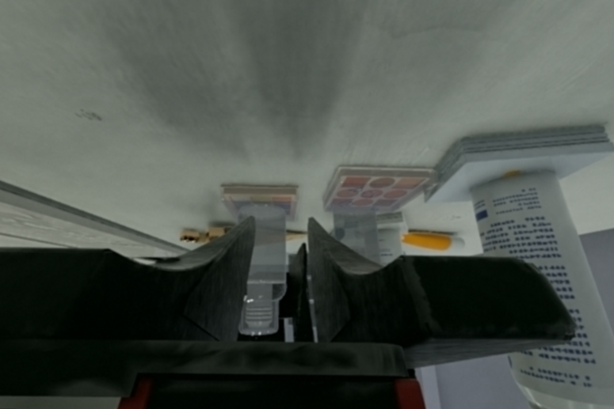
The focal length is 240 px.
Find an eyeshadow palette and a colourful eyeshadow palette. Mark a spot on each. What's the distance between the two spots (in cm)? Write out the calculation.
Eyeshadow palette: at (373, 183), depth ≈ 17.3 cm
Colourful eyeshadow palette: at (253, 192), depth ≈ 20.7 cm
Difference across the image ≈ 9.1 cm
Depth difference = 20.7 − 17.3 = 3.4 cm
Distance = √(difference across the image² + depth difference²) = √(9.1² + 3.4²) = 9.7 cm
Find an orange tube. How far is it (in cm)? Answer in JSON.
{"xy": [437, 242], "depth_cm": 36.8}
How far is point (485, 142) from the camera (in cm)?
14.1
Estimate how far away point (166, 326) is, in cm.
5.2
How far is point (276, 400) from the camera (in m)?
0.03
